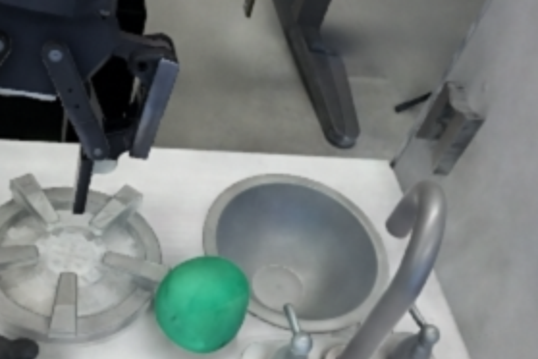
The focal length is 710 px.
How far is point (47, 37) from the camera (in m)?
0.330
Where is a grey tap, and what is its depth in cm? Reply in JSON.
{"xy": [427, 215], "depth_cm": 43.7}
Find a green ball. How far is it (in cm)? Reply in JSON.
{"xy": [220, 302], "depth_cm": 47.2}
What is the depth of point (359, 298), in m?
0.611
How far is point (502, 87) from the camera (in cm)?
55.5
